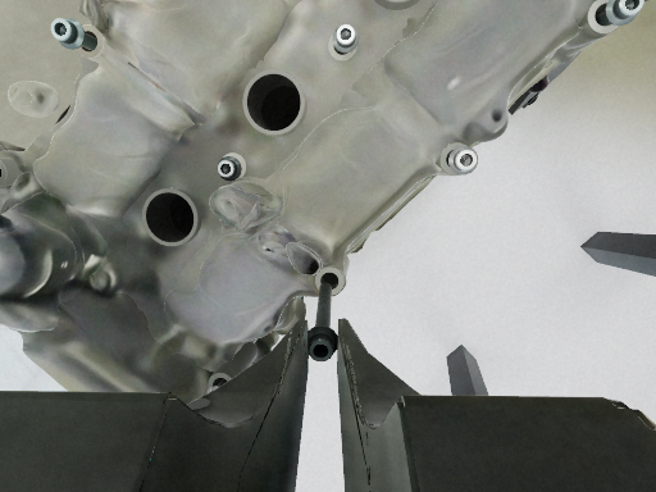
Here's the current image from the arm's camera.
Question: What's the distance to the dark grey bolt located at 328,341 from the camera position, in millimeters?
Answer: 138 mm.

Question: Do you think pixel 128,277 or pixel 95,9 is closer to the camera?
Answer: Pixel 95,9.

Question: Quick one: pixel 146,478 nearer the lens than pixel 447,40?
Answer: Yes.

